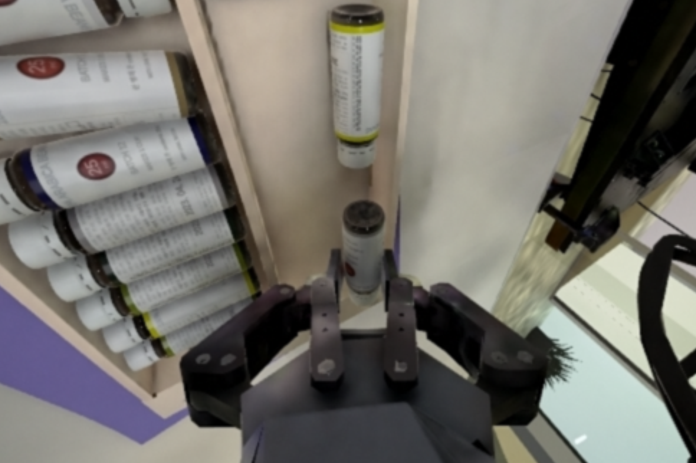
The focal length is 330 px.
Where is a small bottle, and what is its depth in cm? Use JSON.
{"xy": [364, 265], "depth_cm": 19.1}
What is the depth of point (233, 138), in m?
0.135
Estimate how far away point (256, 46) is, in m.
0.143
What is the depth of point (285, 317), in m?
0.158
